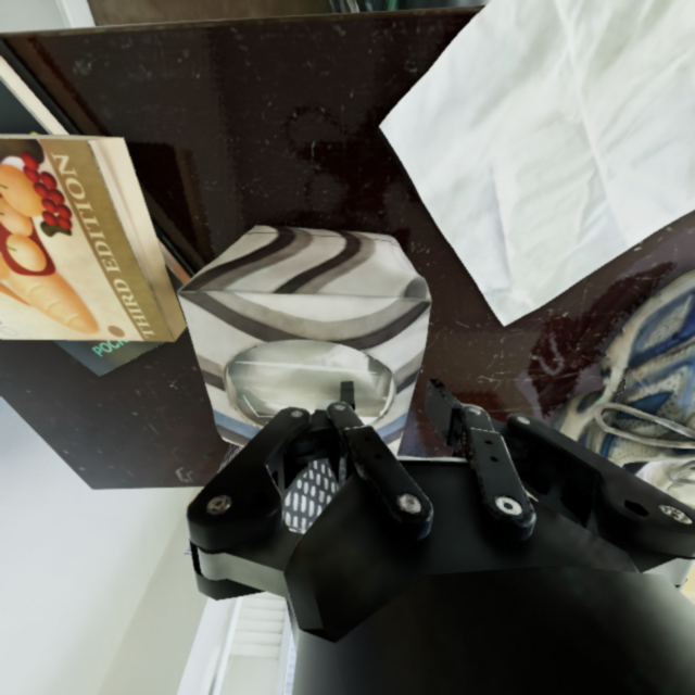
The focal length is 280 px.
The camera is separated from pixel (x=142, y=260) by 0.189 m.
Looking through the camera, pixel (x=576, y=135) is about 0.191 m away.
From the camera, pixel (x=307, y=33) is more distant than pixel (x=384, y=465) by 0.084 m.
